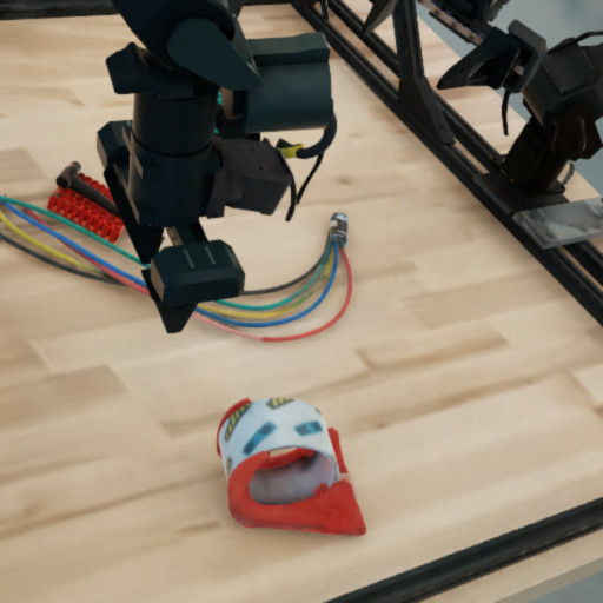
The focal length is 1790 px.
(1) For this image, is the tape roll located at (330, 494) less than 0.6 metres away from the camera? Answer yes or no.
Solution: No.
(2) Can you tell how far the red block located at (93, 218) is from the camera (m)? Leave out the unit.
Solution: 1.56
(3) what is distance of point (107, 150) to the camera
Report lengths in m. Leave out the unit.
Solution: 1.31
